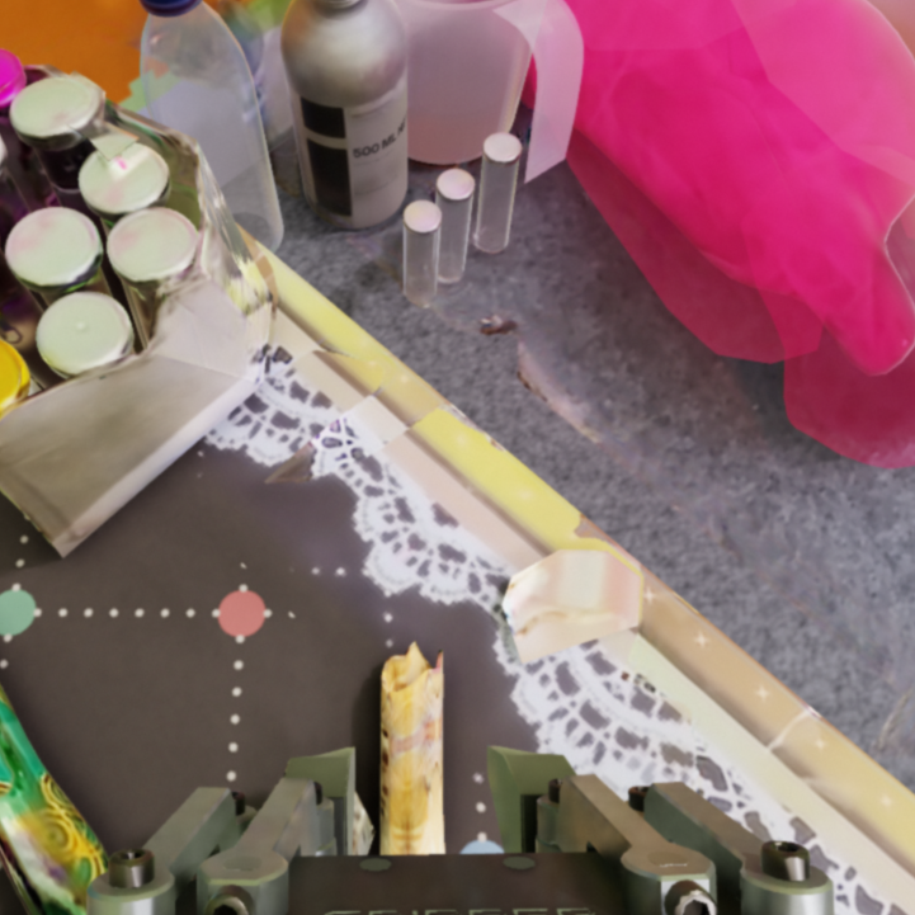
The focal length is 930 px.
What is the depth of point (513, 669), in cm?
26.8
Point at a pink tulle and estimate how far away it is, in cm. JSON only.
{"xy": [802, 196], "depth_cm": 49.4}
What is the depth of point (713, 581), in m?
0.533
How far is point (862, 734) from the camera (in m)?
0.498
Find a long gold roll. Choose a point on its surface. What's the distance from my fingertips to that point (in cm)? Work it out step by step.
Where the fingertips would meet: pixel (421, 759), depth ≈ 22.4 cm
Long gold roll: pixel (401, 777), depth ≈ 24.0 cm
Ahead = object depth - fingertip depth = 24.0 - 22.4 = 1.6 cm
Right of the fingertips ≈ -0.4 cm
Down from the fingertips ≈ 1.0 cm
Total distance = √(ahead² + right² + down²) = √(1.6² + (-0.4)² + 1.0²) = 1.9 cm
